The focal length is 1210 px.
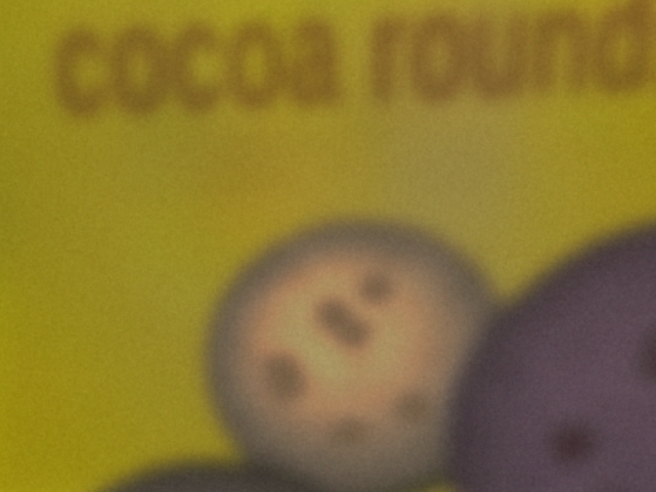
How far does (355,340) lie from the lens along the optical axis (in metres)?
0.076

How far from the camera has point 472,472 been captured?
0.077m

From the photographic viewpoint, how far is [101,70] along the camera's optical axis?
0.073 meters

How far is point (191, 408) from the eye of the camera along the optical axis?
0.254ft

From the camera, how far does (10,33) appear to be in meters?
0.073

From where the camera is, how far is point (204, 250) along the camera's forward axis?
2.96 inches

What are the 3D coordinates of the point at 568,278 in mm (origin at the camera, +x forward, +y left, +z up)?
(74, -15, -2)

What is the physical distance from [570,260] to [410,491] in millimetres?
18

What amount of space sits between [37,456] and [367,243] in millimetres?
25

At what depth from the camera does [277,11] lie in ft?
0.235

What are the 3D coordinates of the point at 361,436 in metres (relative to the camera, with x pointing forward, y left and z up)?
(0.077, -0.002, -0.012)

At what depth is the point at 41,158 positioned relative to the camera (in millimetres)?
74

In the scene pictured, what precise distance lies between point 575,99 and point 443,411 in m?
0.021

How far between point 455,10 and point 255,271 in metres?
0.020

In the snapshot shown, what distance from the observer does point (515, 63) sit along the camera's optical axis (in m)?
0.072

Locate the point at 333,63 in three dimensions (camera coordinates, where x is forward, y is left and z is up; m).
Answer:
(0.072, 0.000, 0.011)

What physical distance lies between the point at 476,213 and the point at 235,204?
0.048 feet
